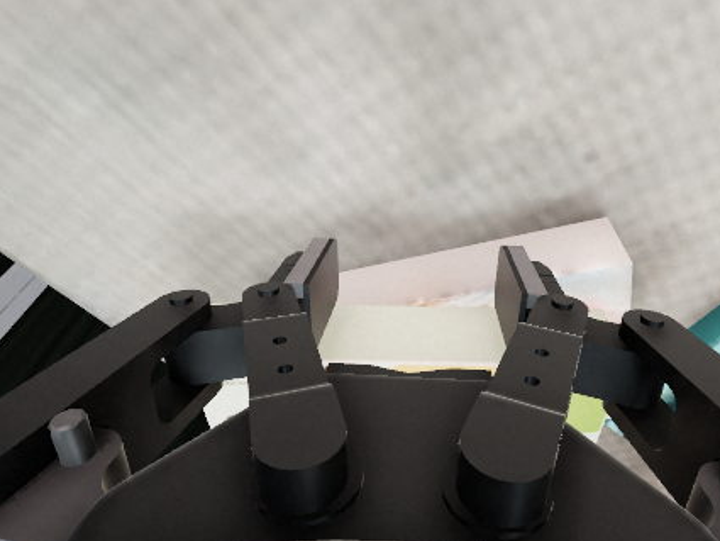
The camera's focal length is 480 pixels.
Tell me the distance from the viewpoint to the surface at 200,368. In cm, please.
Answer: 11.5 centimetres
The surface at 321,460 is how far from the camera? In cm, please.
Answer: 5.9 centimetres
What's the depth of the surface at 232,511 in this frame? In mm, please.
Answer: 63 millimetres
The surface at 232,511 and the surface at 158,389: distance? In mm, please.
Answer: 61 millimetres
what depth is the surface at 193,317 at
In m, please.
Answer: 0.109 metres
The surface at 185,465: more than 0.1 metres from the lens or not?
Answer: no
